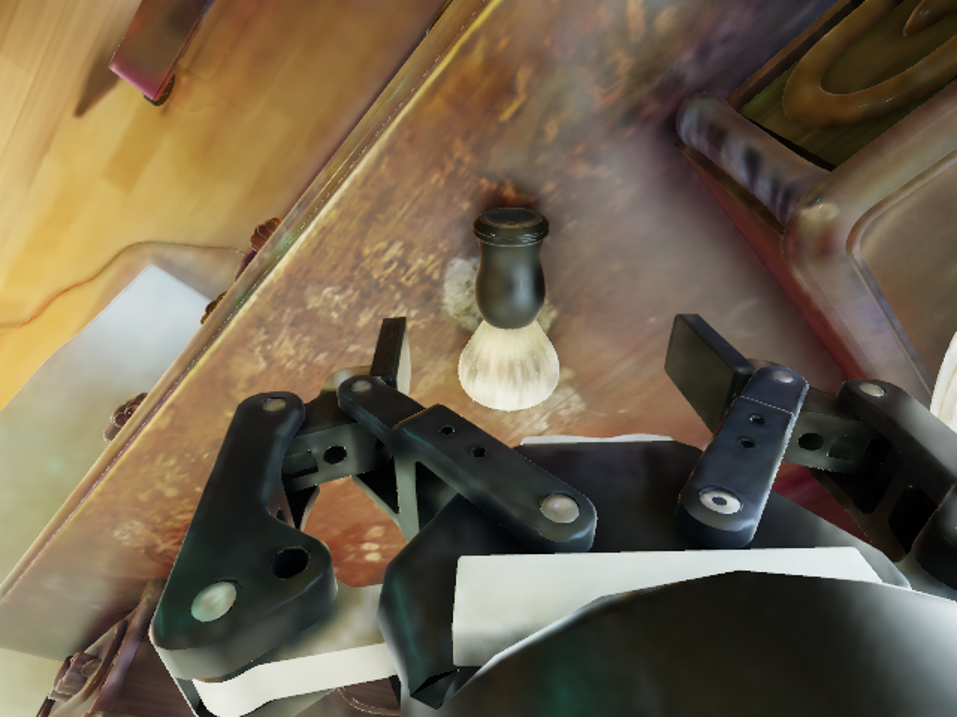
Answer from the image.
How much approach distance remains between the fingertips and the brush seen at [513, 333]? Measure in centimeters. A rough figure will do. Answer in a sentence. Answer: Counting only the direction the gripper points, the brush seen at [513, 333] is ahead of the jaw tips by 7 centimeters.
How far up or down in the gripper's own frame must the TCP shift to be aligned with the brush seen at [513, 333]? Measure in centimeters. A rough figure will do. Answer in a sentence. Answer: The up/down move of the end effector in its own frame that lines it up with the brush seen at [513, 333] is 4 centimeters down.
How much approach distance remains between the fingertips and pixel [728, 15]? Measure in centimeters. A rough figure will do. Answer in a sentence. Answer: Counting only the direction the gripper points, pixel [728, 15] is ahead of the jaw tips by 8 centimeters.
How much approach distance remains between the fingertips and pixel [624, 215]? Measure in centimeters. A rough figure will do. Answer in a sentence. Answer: Counting only the direction the gripper points, pixel [624, 215] is ahead of the jaw tips by 10 centimeters.
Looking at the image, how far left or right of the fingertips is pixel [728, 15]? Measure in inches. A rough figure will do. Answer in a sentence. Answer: The sideways correction needed to align the end effector with pixel [728, 15] is 3 inches right.
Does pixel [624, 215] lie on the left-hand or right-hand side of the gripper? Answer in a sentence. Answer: Measured against the claw, pixel [624, 215] lies right.
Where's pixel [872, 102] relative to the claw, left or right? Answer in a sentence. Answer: Relative to the end effector, pixel [872, 102] falls on the right.
